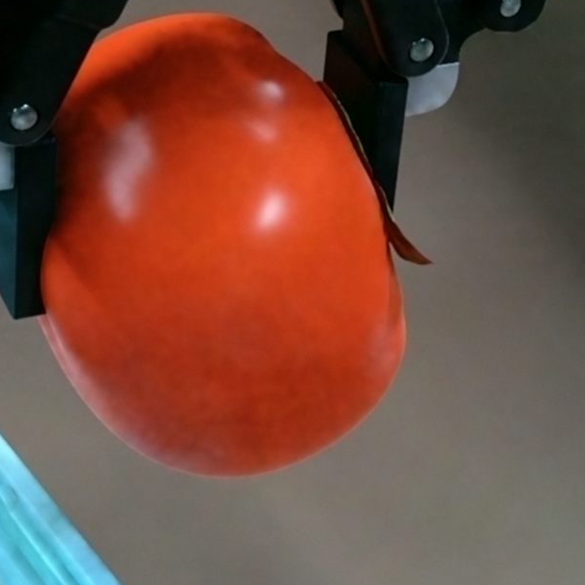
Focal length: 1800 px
| estimated depth of the tomato seen at (x=208, y=329) | 0.311 m |
| the surface at (x=528, y=281) z distance from camera | 0.719 m |
| the surface at (x=302, y=89) depth from viewpoint | 0.319 m |
| depth reading for the surface at (x=226, y=147) | 0.309 m |
| measured depth of the surface at (x=538, y=190) | 0.767 m |
| the surface at (x=516, y=205) depth (from camera) | 0.758 m |
